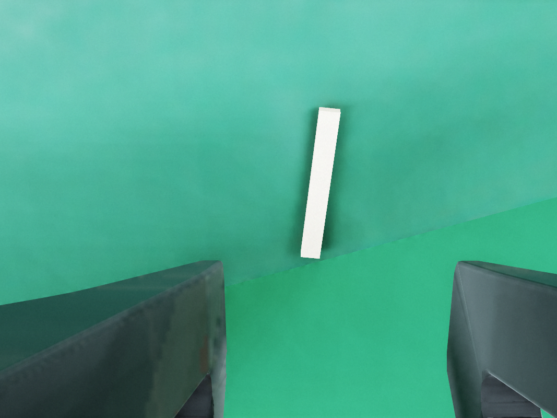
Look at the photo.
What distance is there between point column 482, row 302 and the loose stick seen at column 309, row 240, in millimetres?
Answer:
39 millimeters
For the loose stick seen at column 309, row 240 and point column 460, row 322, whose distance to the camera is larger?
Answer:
The loose stick seen at column 309, row 240
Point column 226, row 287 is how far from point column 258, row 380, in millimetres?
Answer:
22 millimeters
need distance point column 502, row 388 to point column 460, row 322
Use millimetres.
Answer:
10 millimeters
